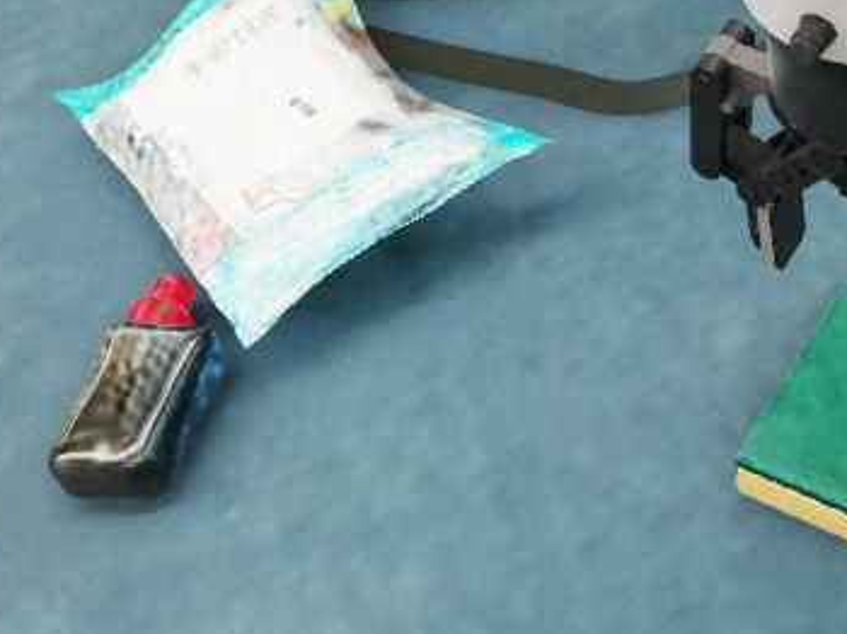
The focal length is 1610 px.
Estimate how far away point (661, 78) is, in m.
0.785
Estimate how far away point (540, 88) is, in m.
0.792
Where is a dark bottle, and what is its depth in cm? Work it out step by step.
Location: (163, 381)
Opposite edges: (97, 500), (178, 324)
Span in pixels = sqrt((178 - 97)**2 + (500 - 324)**2) = 194 px
Physical span ~ 8.1 cm
Distance from the camera = focal length * physical span / span in pixels = 1610 * 8.1 / 194 = 67.2 cm
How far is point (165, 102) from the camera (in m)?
0.773
